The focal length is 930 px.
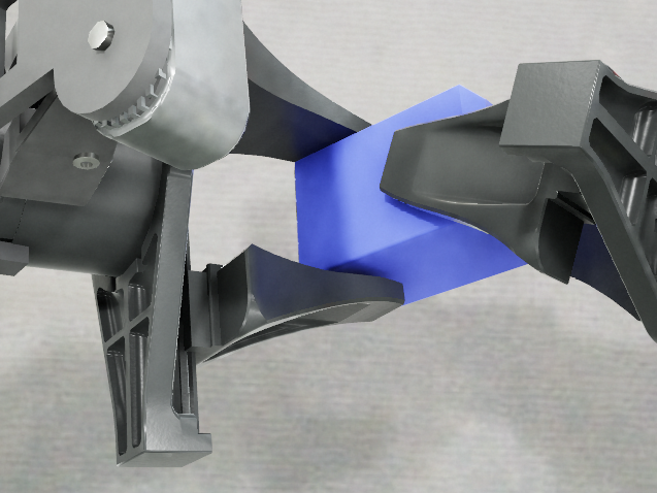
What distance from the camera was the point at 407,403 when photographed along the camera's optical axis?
435 millimetres

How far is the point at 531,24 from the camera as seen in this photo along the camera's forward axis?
1.590 ft

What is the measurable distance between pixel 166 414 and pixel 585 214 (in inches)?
4.72

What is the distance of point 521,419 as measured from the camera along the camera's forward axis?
0.44 m

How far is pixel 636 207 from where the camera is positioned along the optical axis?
215 millimetres

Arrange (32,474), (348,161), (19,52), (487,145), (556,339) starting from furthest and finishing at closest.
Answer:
1. (556,339)
2. (32,474)
3. (348,161)
4. (487,145)
5. (19,52)

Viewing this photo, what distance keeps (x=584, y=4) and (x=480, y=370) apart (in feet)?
0.66

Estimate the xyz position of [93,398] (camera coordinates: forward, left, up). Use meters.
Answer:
(0.426, 0.108, -0.070)

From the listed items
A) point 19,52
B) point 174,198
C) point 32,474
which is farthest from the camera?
point 32,474

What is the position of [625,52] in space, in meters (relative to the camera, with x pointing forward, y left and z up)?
(0.484, -0.154, 0.101)

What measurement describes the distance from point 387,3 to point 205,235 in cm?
15.4

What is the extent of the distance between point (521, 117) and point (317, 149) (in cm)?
13.3

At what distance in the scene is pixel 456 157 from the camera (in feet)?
0.89

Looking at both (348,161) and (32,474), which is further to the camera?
(32,474)

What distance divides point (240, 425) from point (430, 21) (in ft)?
0.74

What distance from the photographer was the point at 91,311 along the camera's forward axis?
0.44 m

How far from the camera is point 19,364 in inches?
16.85

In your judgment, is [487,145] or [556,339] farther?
[556,339]

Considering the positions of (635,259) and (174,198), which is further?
(174,198)

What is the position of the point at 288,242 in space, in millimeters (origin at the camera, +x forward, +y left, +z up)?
(449, 19, 2)

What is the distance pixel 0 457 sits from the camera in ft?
1.37

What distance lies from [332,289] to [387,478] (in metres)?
0.18

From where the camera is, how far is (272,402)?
1.414 ft
